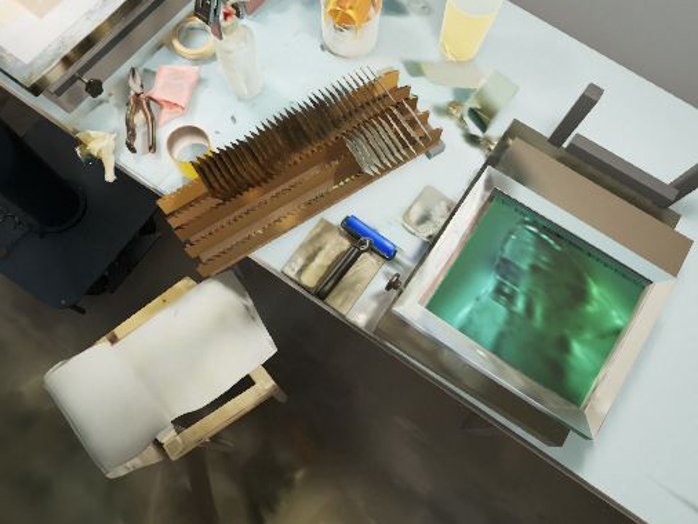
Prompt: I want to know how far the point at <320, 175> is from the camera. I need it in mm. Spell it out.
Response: Nine hundred eighty-one millimetres

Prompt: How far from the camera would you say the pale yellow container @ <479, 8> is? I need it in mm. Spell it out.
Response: One thousand one hundred forty-three millimetres

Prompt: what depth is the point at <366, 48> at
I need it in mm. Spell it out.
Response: One thousand one hundred forty-four millimetres

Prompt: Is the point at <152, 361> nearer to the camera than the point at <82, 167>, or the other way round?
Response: The point at <152, 361>

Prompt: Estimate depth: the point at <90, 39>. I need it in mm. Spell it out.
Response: Nine hundred ninety-four millimetres

